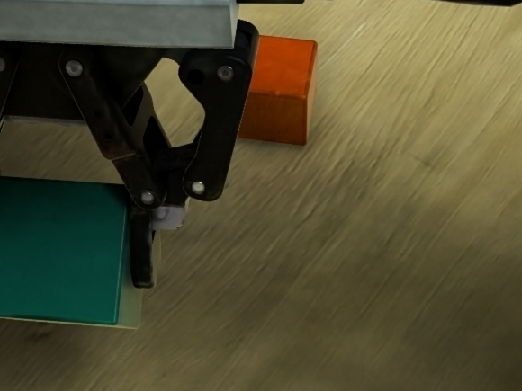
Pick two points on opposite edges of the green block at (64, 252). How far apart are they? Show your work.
Actual span ~ 5.0 cm
Opposite edges: (59, 322), (70, 180)
Span in pixels = sqrt((70 - 59)**2 + (322 - 180)**2) = 142 px
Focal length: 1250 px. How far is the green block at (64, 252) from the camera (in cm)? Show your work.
Depth = focal length * actual span / span in pixels = 1250 * 5.0 / 142 = 44.0 cm
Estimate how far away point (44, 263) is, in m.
0.44
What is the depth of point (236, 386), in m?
0.56
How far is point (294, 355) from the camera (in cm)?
56.6
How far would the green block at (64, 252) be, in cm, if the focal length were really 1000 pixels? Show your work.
Depth = focal length * actual span / span in pixels = 1000 * 5.0 / 142 = 35.2 cm
